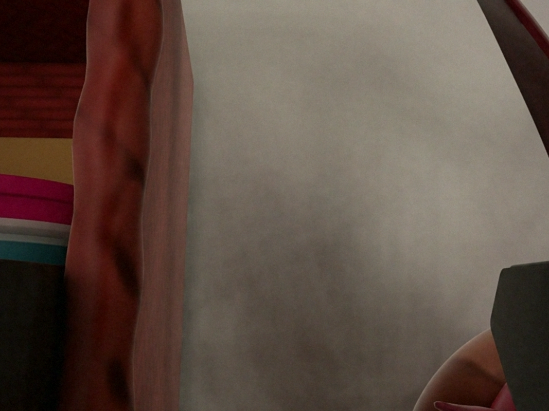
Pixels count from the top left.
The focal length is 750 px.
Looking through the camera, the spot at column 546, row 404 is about 9 cm away.
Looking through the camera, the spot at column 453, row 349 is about 27 cm away.
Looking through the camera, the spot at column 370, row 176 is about 28 cm away.
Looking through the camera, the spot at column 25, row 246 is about 19 cm away.
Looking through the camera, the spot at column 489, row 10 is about 14 cm away.
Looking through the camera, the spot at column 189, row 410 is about 27 cm away.
